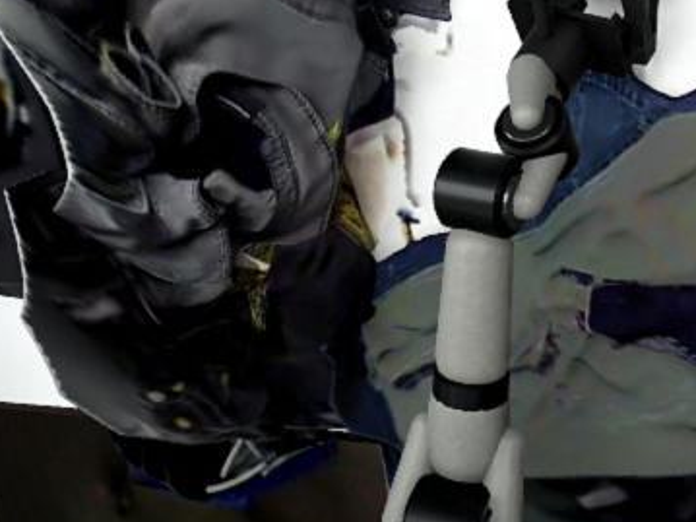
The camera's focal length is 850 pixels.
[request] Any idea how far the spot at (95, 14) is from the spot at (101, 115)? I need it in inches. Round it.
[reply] 3 in.
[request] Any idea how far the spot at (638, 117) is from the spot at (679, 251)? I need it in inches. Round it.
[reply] 5 in.
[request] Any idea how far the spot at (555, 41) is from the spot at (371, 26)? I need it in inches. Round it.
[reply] 11 in.
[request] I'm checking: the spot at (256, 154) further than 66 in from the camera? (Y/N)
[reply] N.
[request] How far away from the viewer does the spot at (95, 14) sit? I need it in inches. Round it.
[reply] 31 in.
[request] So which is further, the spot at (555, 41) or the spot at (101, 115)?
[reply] The spot at (101, 115).
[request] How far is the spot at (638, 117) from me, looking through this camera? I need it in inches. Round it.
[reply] 29 in.
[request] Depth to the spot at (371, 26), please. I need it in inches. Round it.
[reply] 34 in.
